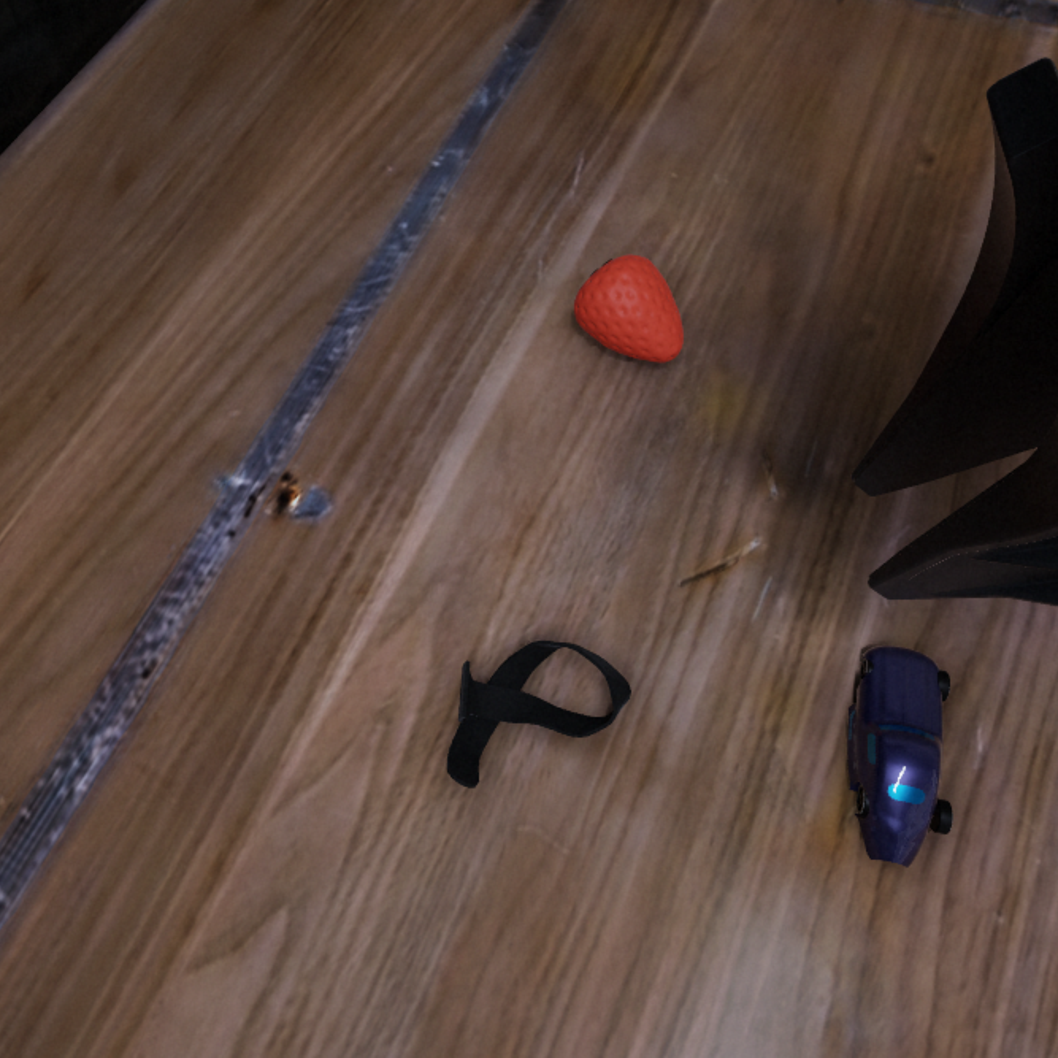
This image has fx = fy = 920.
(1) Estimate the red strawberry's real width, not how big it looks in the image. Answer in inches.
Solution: 2.0
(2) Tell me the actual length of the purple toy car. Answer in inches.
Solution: 2.9
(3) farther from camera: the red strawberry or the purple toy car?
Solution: red strawberry
